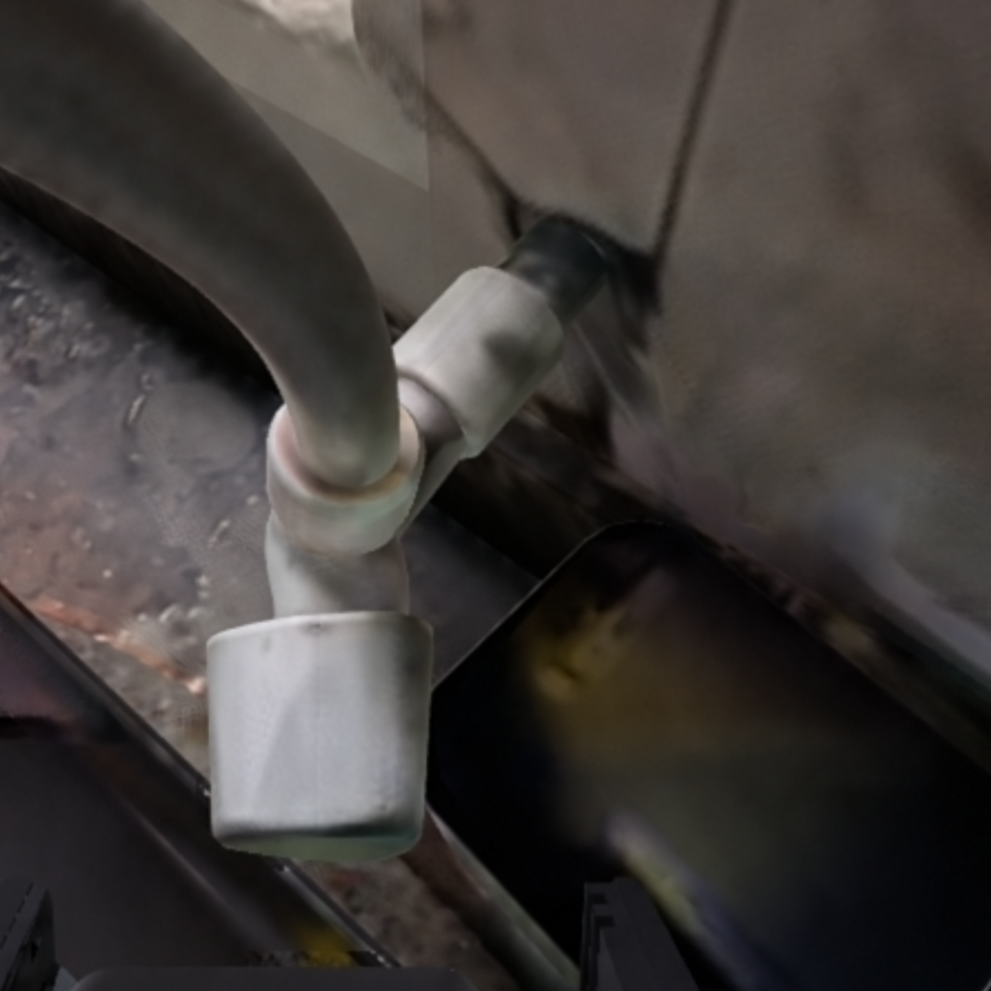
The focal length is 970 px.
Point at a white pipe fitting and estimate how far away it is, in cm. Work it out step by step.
Position in the image: (285, 689)
Edges: (319, 613), (319, 859)
Size in pixels = 859 − 613 = 246 px
Physical size ≈ 4.5 cm
Depth = focal length × physical size ÷ size in pixels = 970 × 4.5 ÷ 246 = 17.7 cm
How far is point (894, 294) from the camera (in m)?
0.186
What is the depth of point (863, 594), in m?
0.266
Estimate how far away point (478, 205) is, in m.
0.255
